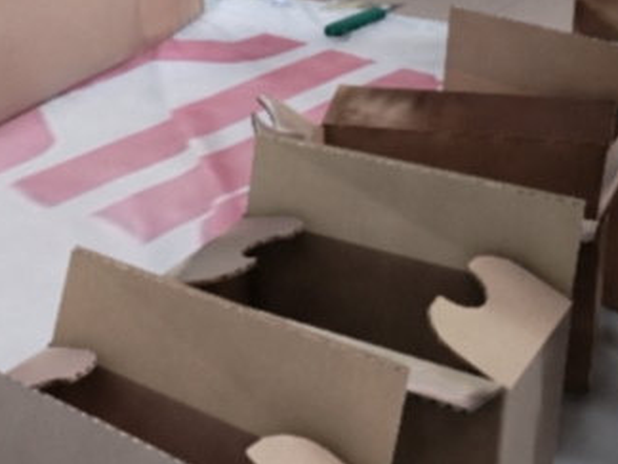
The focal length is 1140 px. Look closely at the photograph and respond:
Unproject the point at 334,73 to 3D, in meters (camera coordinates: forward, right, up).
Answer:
(1.438, 0.032, 0.199)

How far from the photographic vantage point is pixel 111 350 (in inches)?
23.08

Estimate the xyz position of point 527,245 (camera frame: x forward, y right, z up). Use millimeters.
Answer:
(651, 120, -7)

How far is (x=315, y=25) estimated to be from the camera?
1.632m

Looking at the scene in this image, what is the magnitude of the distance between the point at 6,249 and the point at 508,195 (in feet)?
1.735

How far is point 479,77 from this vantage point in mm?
955

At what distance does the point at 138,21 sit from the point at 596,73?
0.786 meters

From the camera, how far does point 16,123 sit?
131.2 cm

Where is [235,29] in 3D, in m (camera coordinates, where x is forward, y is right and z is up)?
(1.629, -0.105, 0.291)

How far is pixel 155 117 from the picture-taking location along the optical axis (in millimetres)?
1316

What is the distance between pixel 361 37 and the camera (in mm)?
1574

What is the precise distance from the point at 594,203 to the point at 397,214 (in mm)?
220

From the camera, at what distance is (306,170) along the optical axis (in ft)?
2.330

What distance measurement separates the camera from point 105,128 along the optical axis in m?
1.286

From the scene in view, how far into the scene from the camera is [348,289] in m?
0.718
